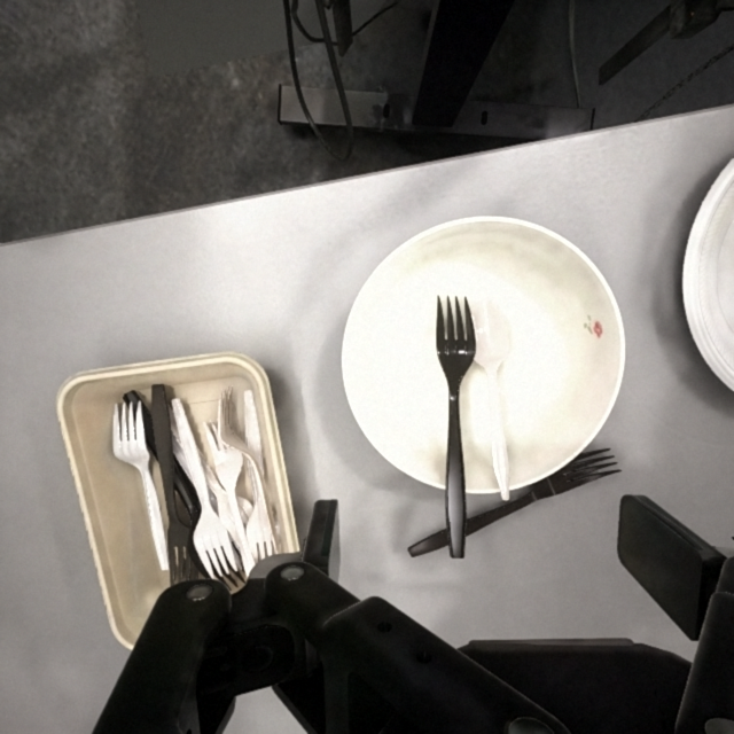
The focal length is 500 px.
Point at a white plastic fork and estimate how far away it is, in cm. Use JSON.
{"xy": [216, 538], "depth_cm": 38.1}
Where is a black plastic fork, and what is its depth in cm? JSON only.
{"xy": [454, 351], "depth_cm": 33.7}
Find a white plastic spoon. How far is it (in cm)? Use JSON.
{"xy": [494, 322], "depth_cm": 36.8}
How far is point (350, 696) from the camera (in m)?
0.08
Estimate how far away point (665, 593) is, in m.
0.13
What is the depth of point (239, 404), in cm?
39.3
